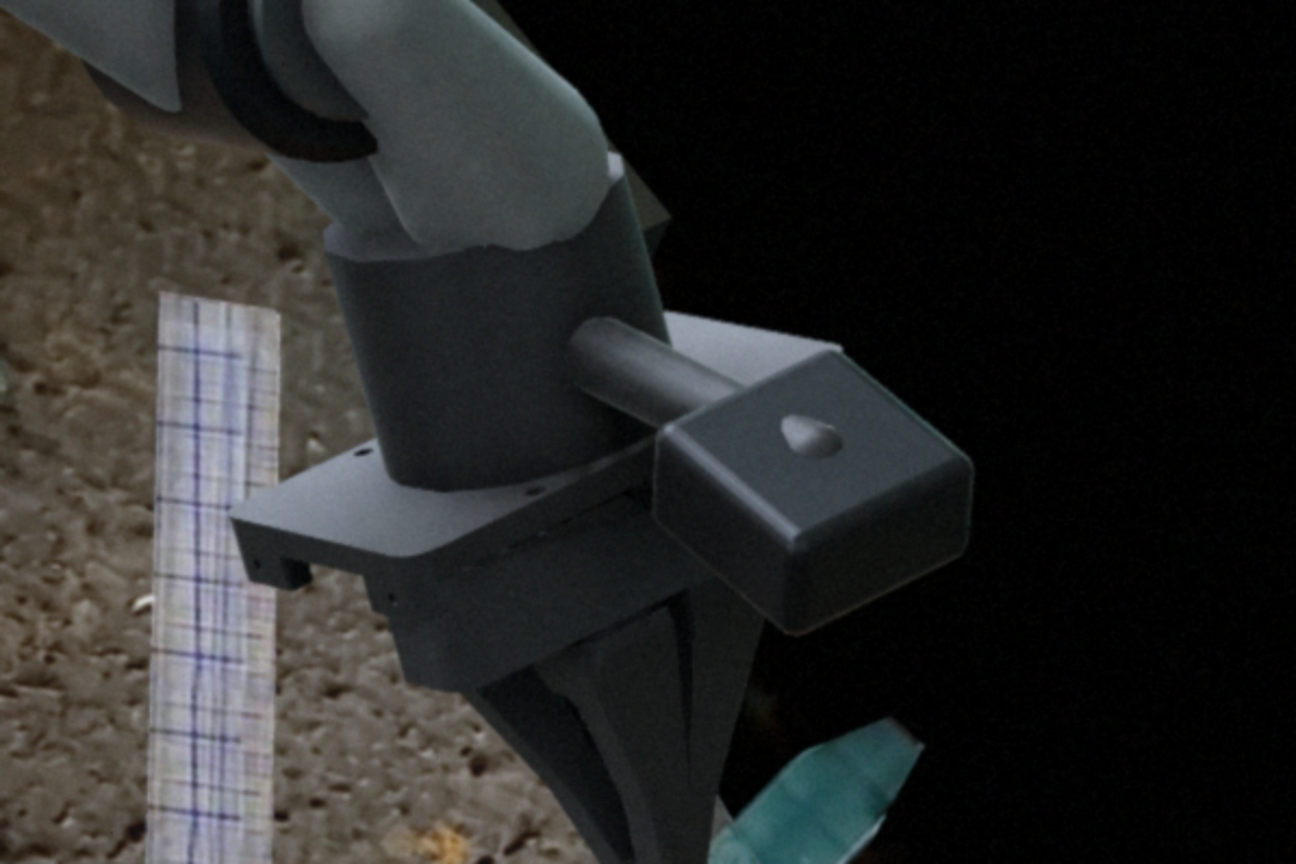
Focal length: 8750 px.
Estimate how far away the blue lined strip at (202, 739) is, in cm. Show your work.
Actual size ≈ 2.8 cm
Edge pixels: (150, 738), (273, 741)
Apparent size = √((273 − 150)² + (741 − 738)²) = 123 px
Distance from the camera = focal length × actual size ÷ apparent size = 8750 × 2.8 ÷ 123 = 199.2 cm
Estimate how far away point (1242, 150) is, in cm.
236.4
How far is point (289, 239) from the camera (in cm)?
201.6
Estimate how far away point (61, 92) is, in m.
2.017
